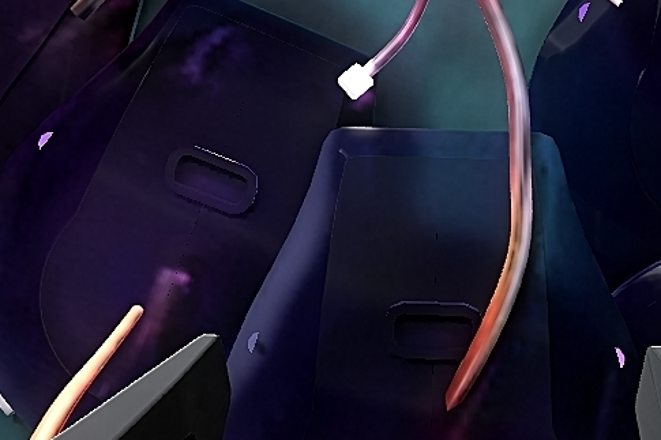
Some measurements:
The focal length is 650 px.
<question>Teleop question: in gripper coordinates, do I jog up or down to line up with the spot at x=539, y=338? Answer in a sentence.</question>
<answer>In the gripper's own frame, pointing straight at the spot at x=539, y=338 requires the gripper to move down.</answer>
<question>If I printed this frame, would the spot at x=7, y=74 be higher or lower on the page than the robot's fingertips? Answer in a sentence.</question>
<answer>The spot at x=7, y=74 is higher in the frame.</answer>
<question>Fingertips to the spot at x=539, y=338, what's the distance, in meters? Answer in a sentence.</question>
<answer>The distance from the fingertips to the spot at x=539, y=338 is 0.032 m.</answer>
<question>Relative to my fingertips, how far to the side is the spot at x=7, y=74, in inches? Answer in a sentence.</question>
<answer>The lateral move that lines the hand up with the spot at x=7, y=74 is 3.9 in left.</answer>
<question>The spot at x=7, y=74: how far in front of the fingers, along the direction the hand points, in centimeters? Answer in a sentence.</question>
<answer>The spot at x=7, y=74 lies ahead of the gripper tips, along the gripper axis, by 6.2 cm.</answer>
